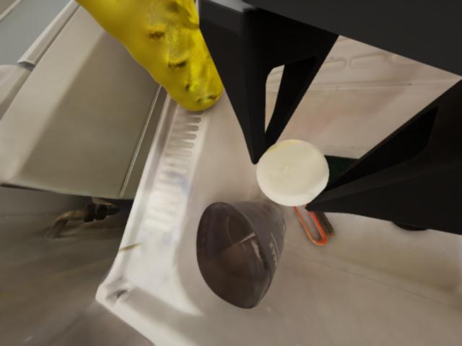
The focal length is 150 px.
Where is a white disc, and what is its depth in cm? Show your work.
Position in the image: (279, 179)
Opposite edges: (267, 197), (316, 148)
Size in the image = √((316 − 267)² + (197 − 148)²) = 69 px
True size ≈ 4.2 cm
Distance from the camera = focal length × true size ÷ size in the image = 150 × 4.2 ÷ 69 = 9.1 cm
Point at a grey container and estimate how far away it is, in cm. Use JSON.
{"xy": [240, 228], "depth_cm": 23.6}
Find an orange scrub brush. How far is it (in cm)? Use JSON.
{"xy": [323, 221], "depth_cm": 30.1}
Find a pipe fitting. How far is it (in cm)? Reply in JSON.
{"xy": [95, 213], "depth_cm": 25.4}
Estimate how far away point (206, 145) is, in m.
0.17
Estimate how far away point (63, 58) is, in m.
0.18
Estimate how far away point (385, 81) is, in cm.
19.5
